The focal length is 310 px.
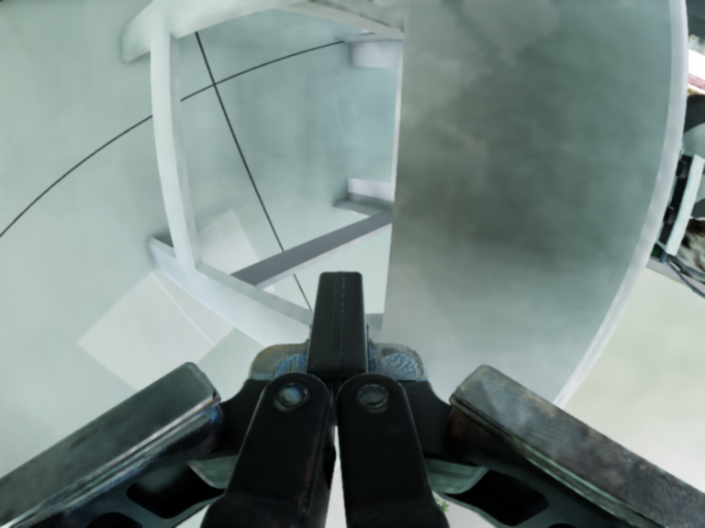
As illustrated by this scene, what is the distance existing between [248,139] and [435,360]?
38.3cm

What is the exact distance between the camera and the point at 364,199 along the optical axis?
54.9 centimetres

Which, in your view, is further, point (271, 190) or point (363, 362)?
point (271, 190)

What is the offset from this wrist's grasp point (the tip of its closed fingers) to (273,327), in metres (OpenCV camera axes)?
(-0.047, 0.031, 0.097)

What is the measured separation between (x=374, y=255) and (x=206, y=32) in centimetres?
58.1

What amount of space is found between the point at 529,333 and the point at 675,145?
7.6 centimetres

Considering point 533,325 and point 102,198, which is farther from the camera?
point 102,198

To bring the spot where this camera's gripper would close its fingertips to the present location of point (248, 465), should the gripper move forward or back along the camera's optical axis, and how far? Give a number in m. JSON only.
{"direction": "back", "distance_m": 0.057}

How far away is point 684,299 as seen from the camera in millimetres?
332

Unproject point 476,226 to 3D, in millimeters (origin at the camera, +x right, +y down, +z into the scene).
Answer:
(38, -11, 87)

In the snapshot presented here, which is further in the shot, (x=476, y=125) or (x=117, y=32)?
(x=117, y=32)

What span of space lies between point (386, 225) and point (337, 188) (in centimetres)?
16.1

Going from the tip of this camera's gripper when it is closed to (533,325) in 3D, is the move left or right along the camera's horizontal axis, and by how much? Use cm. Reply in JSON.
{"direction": "right", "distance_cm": 6.2}

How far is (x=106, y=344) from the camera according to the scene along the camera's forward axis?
1.009ft

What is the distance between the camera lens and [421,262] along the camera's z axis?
10.4cm

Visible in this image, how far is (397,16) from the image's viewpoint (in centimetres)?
7.4

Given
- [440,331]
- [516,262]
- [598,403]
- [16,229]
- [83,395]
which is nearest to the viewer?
[516,262]

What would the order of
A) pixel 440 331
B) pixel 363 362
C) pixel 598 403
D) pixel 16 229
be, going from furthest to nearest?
pixel 598 403
pixel 16 229
pixel 440 331
pixel 363 362

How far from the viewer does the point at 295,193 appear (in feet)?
1.588

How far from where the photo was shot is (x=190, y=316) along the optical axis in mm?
406

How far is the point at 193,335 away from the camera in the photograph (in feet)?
1.376

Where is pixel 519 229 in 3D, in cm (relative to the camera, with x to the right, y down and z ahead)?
(4.8, -1.0, 7.9)

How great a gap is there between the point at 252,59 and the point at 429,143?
378 mm

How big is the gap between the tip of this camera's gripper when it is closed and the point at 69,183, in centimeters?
34.3

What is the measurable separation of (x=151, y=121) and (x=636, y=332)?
907mm

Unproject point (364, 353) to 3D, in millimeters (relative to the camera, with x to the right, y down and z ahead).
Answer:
(2, 18, 59)

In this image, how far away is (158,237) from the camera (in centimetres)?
33.3
